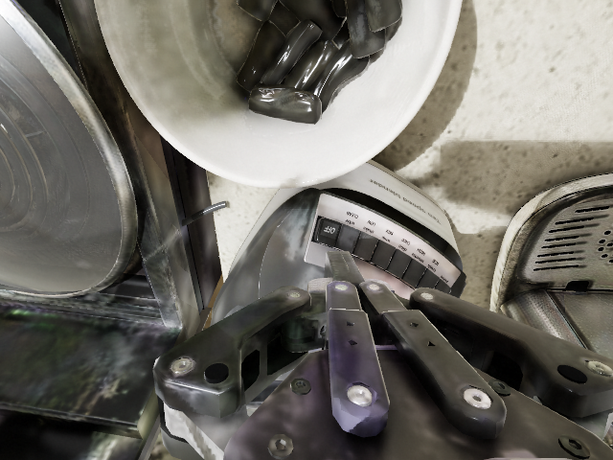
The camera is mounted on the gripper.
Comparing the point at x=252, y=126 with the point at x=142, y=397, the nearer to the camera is the point at x=252, y=126.
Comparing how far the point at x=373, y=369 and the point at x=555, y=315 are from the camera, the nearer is the point at x=373, y=369.
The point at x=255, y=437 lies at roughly 7 centimetres from the camera.
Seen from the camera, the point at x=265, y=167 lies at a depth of 20 centimetres.
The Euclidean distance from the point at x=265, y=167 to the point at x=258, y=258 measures 6 centimetres.
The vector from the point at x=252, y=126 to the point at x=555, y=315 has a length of 27 centimetres.
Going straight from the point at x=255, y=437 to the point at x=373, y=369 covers 3 centimetres.
